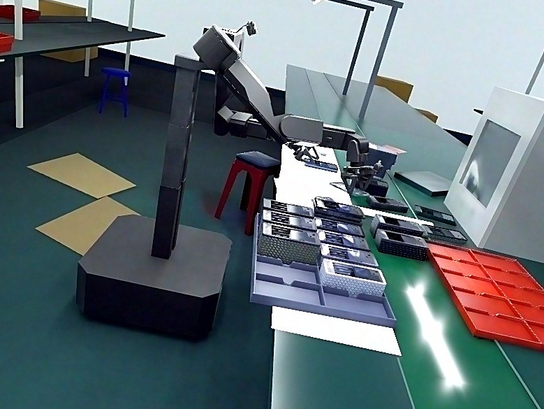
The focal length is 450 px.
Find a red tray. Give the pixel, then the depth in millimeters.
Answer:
(474,275), 1441 millimeters

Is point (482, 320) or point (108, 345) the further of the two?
point (108, 345)

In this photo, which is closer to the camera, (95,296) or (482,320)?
(482,320)

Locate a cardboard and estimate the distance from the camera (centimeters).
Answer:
[105, 183], 324.8 centimeters

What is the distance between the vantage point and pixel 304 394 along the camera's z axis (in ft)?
2.711

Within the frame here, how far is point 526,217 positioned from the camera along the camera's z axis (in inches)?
65.81

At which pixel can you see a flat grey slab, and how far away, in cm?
(420,181), 231.4 cm

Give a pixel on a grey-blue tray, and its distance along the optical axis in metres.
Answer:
(306,285), 1.156 metres

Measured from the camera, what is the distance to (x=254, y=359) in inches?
76.13

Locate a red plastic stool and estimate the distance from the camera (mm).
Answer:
[253,166], 2921 mm

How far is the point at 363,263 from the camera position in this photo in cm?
125.6

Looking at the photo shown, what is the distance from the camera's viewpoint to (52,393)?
154.3 cm

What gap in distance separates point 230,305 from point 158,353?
1.666 ft

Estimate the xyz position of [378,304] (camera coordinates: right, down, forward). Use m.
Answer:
(0.278, 0.261, 1.170)

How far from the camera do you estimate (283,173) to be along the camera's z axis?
2.024 meters

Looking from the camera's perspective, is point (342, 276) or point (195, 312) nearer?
point (342, 276)

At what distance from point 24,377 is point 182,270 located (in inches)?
28.31

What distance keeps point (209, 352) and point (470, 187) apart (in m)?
1.327

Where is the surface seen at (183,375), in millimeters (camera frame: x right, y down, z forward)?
(-354, 679, 1759)

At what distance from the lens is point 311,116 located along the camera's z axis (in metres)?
3.460

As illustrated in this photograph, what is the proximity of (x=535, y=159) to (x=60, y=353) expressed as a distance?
1.892 meters

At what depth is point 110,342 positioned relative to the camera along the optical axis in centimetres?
182.9
